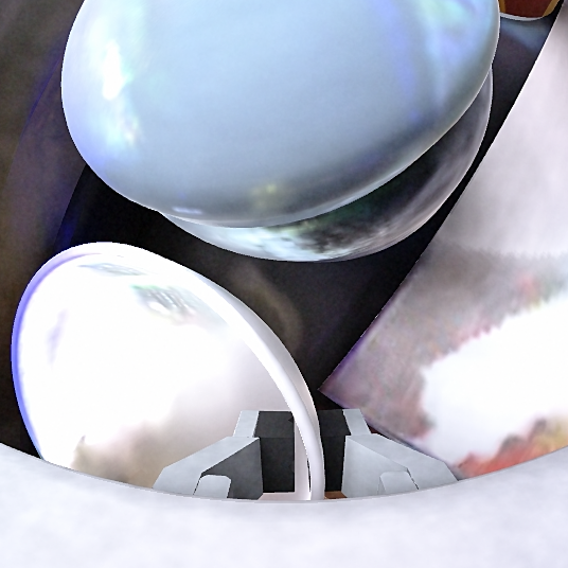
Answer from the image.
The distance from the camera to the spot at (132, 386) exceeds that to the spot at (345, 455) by 6.1 cm.
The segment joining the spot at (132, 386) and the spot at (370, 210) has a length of 12.5 cm.
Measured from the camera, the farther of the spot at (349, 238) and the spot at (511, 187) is the spot at (511, 187).
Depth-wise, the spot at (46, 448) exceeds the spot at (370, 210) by 3.0 cm.
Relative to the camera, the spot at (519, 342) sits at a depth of 11.7 cm.
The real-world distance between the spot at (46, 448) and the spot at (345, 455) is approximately 11.6 cm.
